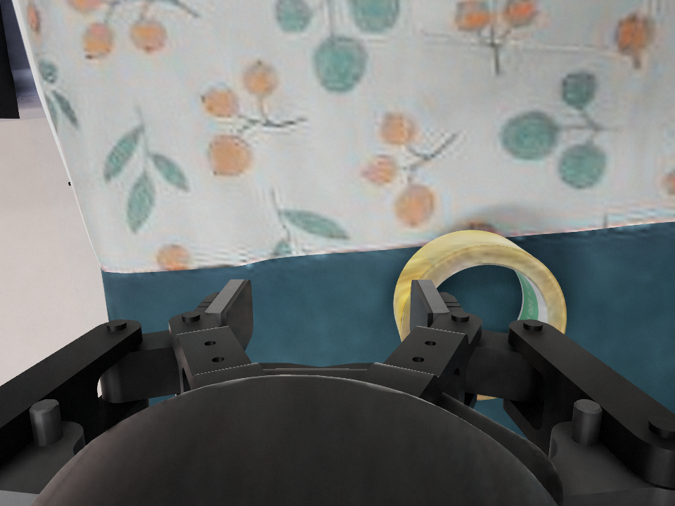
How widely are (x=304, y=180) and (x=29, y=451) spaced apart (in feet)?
0.81

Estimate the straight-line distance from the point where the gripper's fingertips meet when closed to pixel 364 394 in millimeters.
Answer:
132

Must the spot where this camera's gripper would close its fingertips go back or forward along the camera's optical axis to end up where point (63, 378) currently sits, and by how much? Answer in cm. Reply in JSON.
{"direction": "back", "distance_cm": 7.6}

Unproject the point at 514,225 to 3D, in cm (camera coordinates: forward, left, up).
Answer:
(33.3, -11.6, 1.8)

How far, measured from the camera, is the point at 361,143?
12.62 inches

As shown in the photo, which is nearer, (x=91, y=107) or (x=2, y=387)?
(x=2, y=387)

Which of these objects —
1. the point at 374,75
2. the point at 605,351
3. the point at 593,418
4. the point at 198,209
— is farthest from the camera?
the point at 605,351

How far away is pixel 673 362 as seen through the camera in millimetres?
358

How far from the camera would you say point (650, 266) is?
1.117ft

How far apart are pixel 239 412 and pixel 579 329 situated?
13.87 inches

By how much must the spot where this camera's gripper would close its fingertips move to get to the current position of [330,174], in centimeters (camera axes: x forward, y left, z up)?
(14.0, 0.2, 7.0)

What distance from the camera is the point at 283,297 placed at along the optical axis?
34.6 centimetres

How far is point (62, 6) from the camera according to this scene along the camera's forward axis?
30.2 centimetres

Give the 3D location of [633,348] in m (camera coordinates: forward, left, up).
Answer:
(0.355, -0.208, -0.068)

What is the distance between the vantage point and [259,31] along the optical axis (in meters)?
0.30

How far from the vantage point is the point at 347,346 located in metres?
0.35

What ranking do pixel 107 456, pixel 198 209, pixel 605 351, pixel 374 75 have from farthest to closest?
pixel 605 351
pixel 198 209
pixel 374 75
pixel 107 456

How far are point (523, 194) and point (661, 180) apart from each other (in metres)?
0.09

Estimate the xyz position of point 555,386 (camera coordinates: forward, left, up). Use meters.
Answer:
(0.113, -0.049, -0.030)

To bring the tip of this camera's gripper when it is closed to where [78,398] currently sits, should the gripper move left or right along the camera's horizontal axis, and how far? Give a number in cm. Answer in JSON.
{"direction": "left", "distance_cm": 5.5}

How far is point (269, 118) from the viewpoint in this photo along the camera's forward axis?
31.7cm

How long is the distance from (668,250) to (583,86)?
0.13 meters

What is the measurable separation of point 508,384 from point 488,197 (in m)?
0.21

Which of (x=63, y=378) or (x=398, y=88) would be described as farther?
(x=398, y=88)

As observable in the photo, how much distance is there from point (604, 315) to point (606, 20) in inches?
7.50

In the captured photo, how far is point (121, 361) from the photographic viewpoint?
0.439 ft
